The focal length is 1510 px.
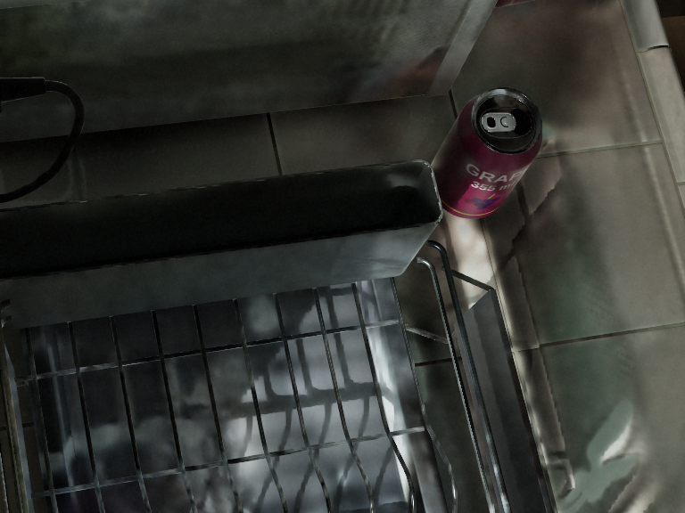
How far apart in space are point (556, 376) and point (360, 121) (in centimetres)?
25.9

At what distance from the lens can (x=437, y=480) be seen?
1096 mm

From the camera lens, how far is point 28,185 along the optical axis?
3.398 feet

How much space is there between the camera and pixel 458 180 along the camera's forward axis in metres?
1.15

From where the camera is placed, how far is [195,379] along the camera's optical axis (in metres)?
1.11

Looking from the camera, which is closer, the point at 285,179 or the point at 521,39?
the point at 285,179

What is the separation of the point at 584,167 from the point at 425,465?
30.5 cm

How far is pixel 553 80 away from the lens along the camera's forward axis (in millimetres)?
1272

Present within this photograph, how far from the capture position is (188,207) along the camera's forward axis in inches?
40.55

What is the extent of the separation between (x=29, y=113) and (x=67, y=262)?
117 mm

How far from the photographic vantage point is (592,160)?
1.25 metres

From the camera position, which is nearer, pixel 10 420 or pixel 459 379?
pixel 10 420

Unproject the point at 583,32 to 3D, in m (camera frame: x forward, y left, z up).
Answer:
(1.295, -0.208, 0.193)

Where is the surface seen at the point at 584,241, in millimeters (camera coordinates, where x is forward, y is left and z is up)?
(1223, -197, 12)

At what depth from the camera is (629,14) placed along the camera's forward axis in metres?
1.31

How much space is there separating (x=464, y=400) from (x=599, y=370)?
0.17 meters

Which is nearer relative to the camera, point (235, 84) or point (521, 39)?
point (235, 84)

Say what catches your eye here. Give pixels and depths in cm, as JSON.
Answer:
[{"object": "purple soda can", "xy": [495, 137], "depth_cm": 110.8}]
